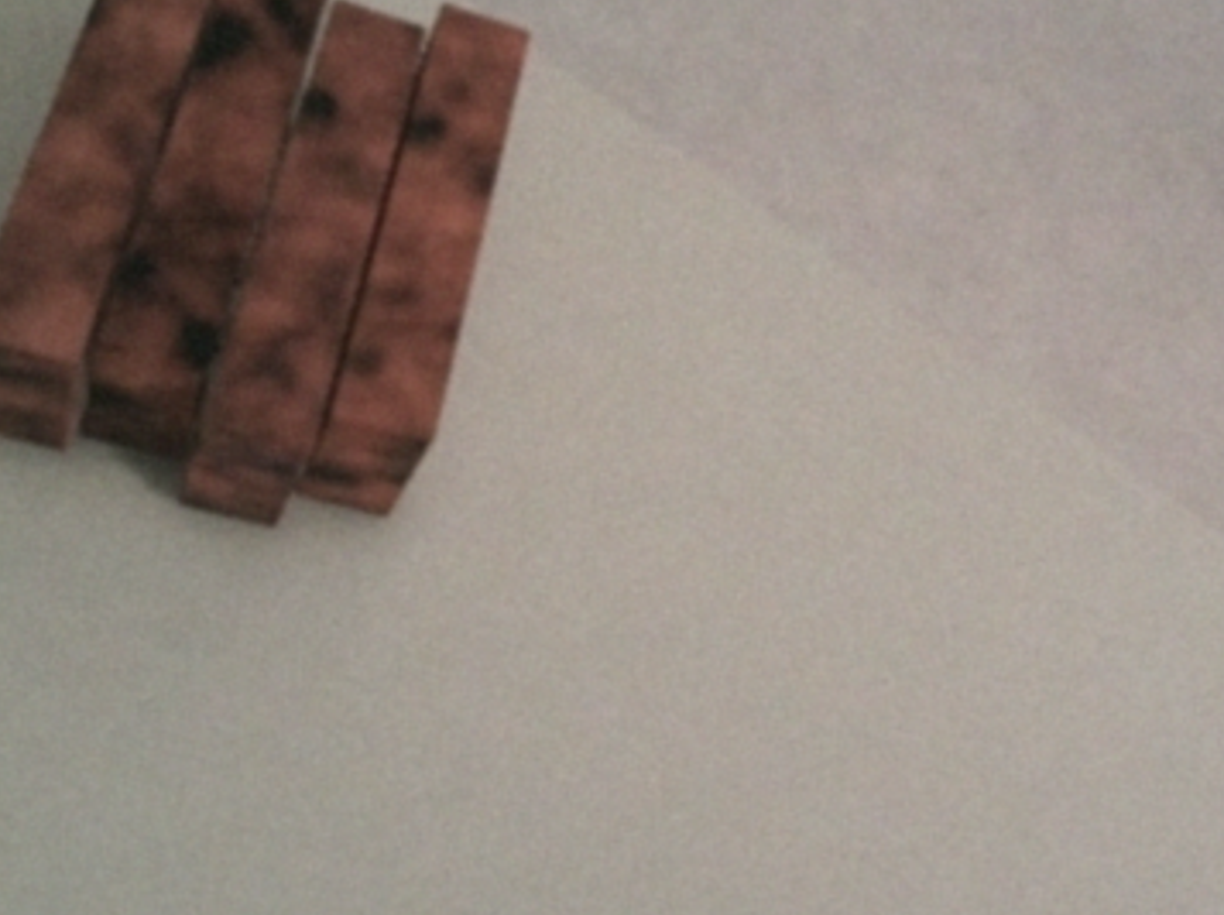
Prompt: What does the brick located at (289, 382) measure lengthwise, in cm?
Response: 24.9 cm

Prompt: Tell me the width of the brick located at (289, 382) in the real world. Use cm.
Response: 4.5 cm

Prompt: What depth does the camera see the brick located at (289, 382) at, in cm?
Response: 73.0 cm

